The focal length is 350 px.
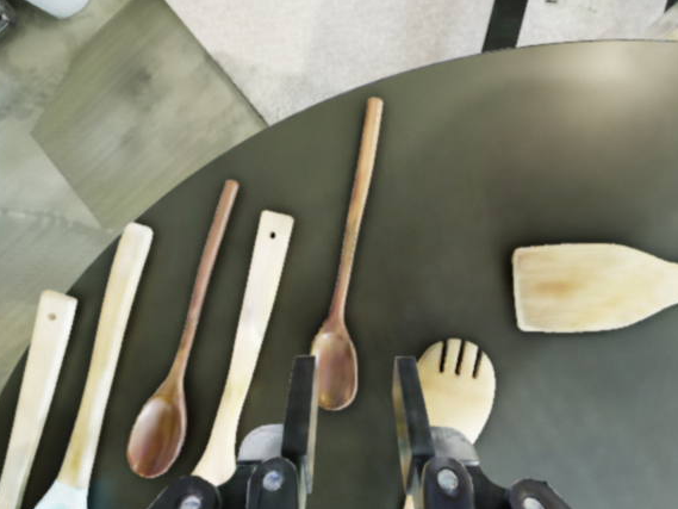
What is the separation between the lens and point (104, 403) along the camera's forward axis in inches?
11.10

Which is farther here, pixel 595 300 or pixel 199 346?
pixel 199 346

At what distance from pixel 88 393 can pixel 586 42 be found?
453 millimetres

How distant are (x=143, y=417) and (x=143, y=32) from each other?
1.236 meters

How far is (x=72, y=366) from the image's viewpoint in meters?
0.292

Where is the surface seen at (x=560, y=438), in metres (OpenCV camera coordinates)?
(0.160, 0.133, 0.246)

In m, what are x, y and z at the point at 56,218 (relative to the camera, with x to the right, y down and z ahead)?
(-0.882, -0.110, 1.136)

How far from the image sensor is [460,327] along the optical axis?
25.6 centimetres

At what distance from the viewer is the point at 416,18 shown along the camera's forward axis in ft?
3.291

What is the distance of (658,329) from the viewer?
24.0 cm

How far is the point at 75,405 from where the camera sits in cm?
29.1

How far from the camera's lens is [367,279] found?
26.5 cm

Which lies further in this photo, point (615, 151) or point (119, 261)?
point (119, 261)

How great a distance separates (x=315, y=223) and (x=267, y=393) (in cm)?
13.7

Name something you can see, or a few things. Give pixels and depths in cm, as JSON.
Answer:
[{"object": "reddish-brown spoon", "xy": [333, 334], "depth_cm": 25.9}, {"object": "dark wooden spoon", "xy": [149, 445], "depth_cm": 27.5}, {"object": "wooden utensil", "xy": [579, 285], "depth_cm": 23.7}]

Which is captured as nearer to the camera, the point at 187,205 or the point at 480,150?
the point at 480,150

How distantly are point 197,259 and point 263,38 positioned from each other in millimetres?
1004

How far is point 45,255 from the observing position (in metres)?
1.139
